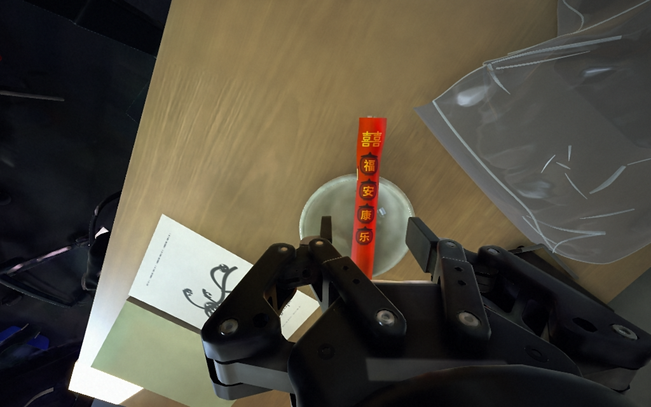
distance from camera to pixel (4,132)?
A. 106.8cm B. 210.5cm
A
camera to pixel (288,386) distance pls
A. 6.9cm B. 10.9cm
A
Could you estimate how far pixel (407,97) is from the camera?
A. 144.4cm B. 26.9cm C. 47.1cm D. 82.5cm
B
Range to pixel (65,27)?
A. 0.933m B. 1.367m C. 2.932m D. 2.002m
A
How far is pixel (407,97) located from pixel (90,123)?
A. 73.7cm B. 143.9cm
B
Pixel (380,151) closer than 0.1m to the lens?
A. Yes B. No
B
